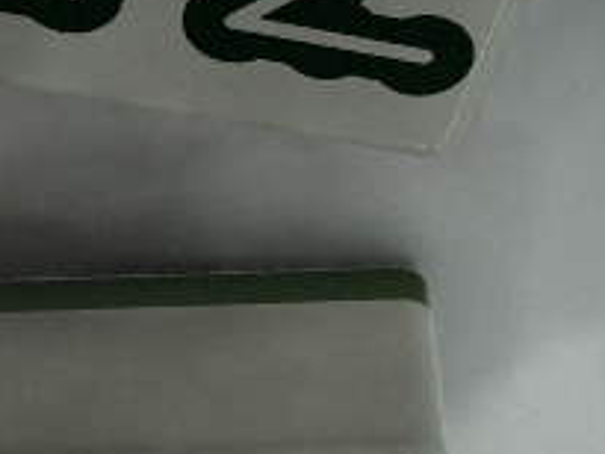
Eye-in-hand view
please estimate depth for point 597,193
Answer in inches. 5.3
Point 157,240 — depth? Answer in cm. 13.8
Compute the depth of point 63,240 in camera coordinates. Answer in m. 0.138
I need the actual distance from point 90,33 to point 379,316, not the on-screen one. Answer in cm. 4.8
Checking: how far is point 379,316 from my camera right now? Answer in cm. 13.5
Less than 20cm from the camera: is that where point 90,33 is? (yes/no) yes
